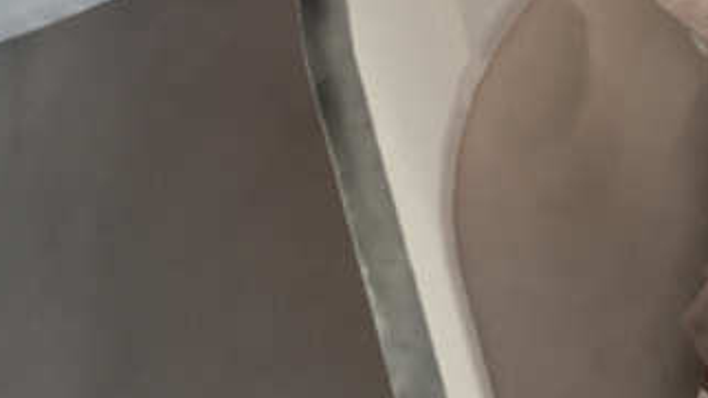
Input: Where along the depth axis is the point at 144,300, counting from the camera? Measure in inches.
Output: 24.9 inches.
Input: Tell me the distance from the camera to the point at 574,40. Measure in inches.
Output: 25.2 inches.
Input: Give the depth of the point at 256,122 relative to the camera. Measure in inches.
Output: 25.1 inches.
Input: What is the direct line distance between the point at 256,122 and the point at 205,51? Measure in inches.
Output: 0.4 inches.
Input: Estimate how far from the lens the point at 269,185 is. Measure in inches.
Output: 25.0 inches.
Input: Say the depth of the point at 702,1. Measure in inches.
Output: 23.6 inches.
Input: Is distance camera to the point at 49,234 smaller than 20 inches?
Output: No.
